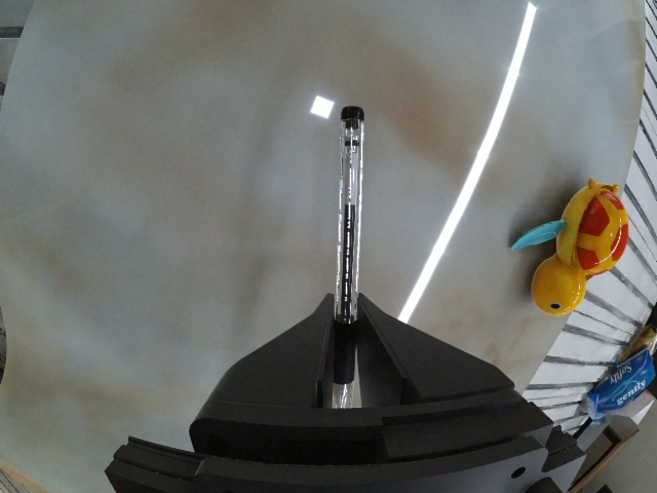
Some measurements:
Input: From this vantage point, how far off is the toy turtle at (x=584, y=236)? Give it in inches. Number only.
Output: 5.9
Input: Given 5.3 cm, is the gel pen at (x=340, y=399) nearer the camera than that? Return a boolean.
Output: false
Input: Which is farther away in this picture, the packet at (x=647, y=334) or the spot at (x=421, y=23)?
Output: packet at (x=647, y=334)
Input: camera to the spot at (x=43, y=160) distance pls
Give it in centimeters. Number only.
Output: 11.6
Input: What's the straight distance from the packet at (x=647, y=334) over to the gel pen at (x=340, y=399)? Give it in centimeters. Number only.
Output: 54.6
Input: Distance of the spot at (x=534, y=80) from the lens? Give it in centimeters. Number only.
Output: 14.6
